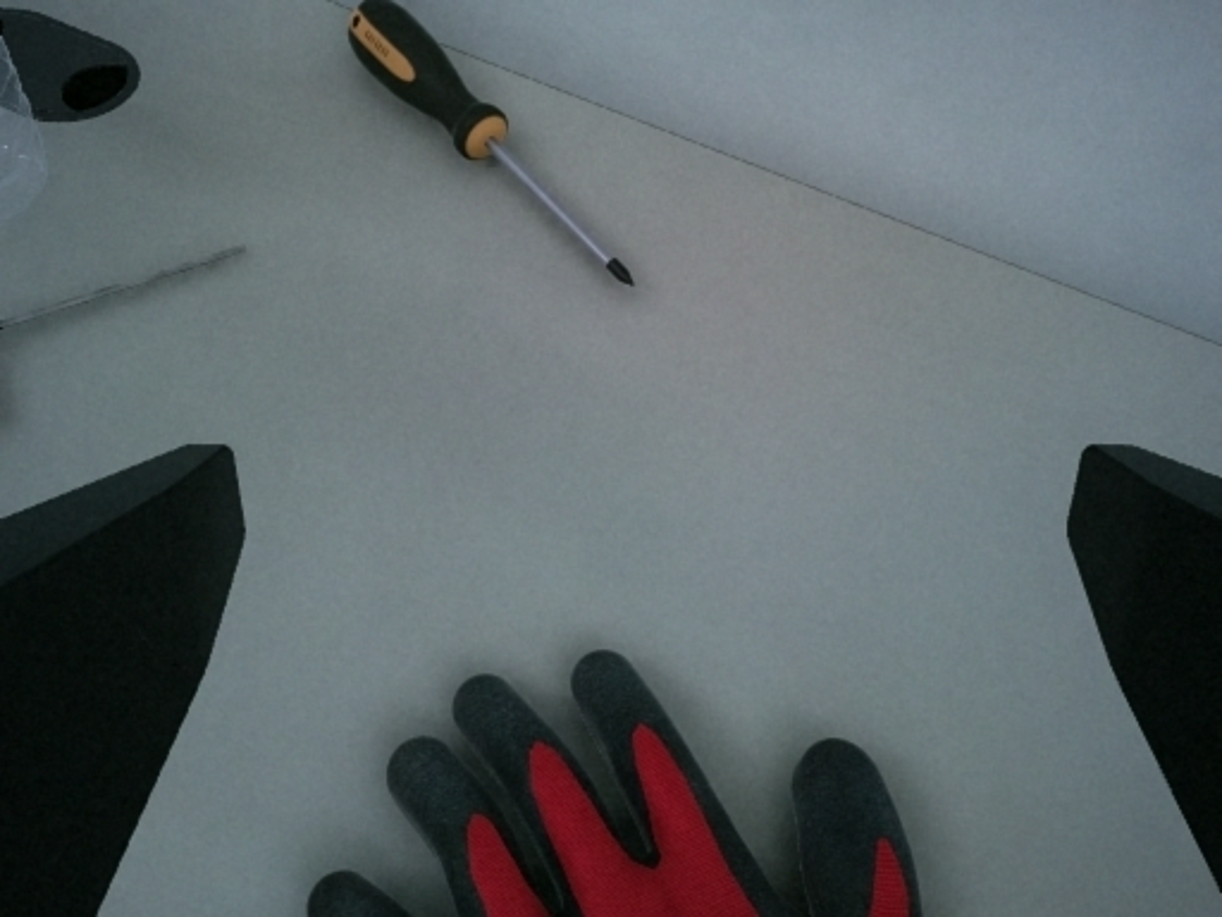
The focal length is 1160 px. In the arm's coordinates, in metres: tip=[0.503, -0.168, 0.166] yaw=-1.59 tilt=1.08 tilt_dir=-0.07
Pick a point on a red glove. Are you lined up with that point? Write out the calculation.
Red glove: at (650, 782)
Going straight down, the gripper lands: below the picture
Offset right in the picture ≈ 0.028 m
Offset up in the picture ≈ 0.055 m
Picture right, in the arm's axes = (cos(yaw), sin(yaw)) = (cos(-1.59), sin(-1.59)) = (-0.019, -1.000)
Picture up, in the arm's axes = (-sin(yaw), cos(yaw)) = (1.000, -0.019)
Move = offset right × picture right + offset up × picture up = 0.028 × (-0.019, -1.000) + 0.055 × (1.000, -0.019) = (0.054, -0.029) m
Goal = tip + move = (0.503, -0.168) + (0.054, -0.029) = (0.557, -0.197) m
Distance to move = √(0.054² + (-0.029)²) = 0.061 m
Lined up (within 0.02 m)? 0.061 ≥ 0.02, so no
